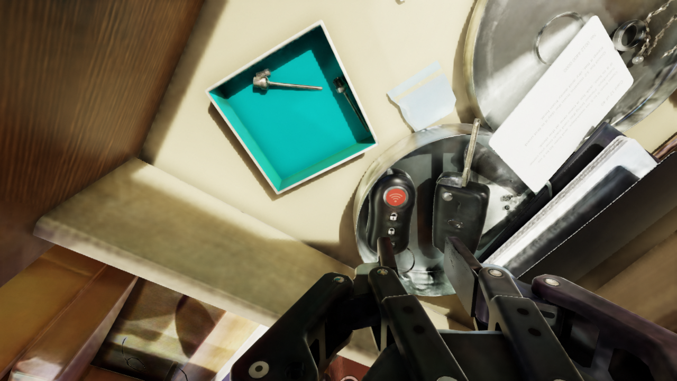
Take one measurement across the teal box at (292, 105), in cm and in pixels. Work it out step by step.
Real size: about 7.2 cm
Edge pixels: (262, 54), (330, 169)
Size in pixels = sqrt((330 - 262)^2 + (169 - 54)^2) = 134 px
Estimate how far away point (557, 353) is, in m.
0.07
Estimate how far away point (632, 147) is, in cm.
15.4
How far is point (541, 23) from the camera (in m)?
0.16
